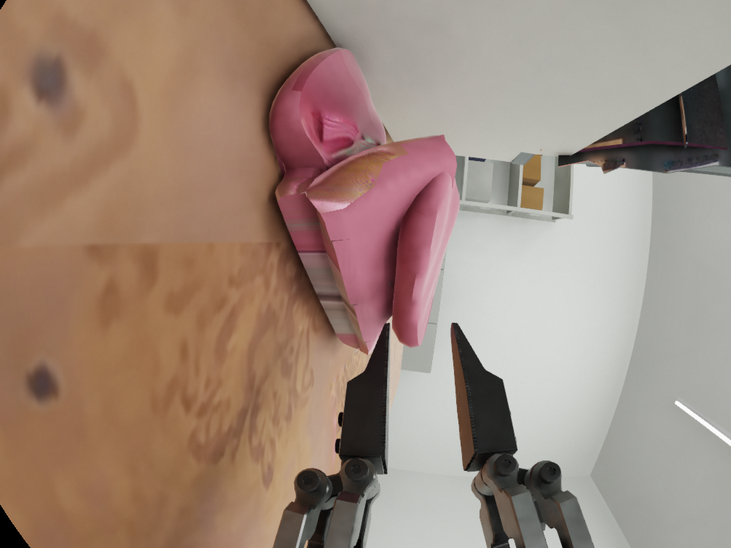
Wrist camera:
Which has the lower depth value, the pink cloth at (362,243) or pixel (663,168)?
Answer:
the pink cloth at (362,243)
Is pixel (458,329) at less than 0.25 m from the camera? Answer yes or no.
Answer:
yes
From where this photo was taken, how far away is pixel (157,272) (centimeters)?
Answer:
7.0 cm
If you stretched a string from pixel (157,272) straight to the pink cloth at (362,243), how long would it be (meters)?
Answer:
0.071 m
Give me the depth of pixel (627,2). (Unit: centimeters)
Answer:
5.7 cm
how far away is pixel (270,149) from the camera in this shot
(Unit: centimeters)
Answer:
11.3 cm
